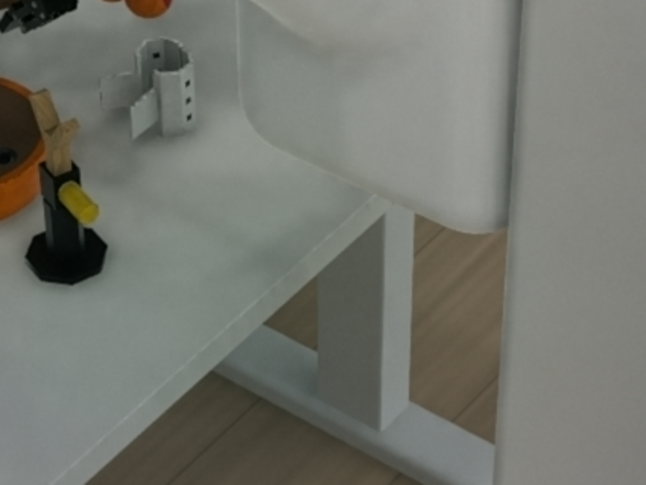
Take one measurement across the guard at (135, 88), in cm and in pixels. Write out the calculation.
Physical size ≈ 6.6 cm
Opposite edges: (100, 90), (194, 85)
Apparent size = sqrt((194 - 100)^2 + (90 - 85)^2) = 94 px
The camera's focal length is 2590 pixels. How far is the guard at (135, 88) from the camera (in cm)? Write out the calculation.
Distance from the camera = focal length * physical size / apparent size = 2590 * 6.6 / 94 = 181.9 cm
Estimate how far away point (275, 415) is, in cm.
263.2
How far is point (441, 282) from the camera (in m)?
2.77
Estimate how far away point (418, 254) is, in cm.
280.7
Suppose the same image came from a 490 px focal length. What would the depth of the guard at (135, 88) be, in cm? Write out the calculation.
Distance from the camera = focal length * physical size / apparent size = 490 * 6.6 / 94 = 34.4 cm
